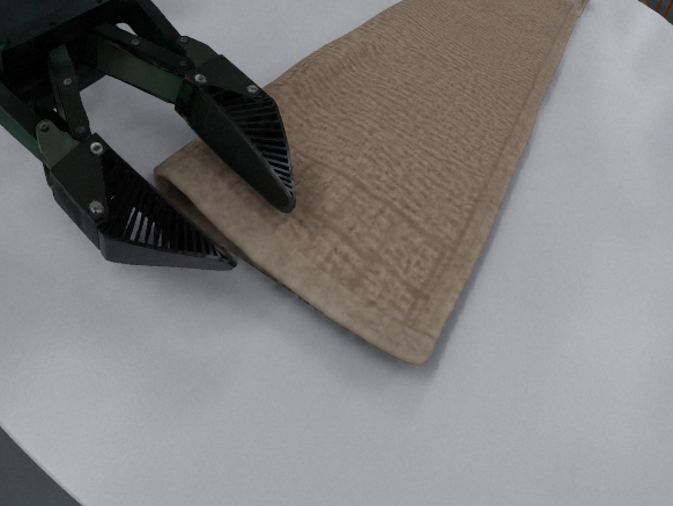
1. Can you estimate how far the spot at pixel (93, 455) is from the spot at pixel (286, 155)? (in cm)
15.1 cm
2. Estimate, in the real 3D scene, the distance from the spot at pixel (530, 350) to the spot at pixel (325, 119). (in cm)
17.7 cm
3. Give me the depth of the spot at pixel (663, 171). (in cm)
33.7 cm
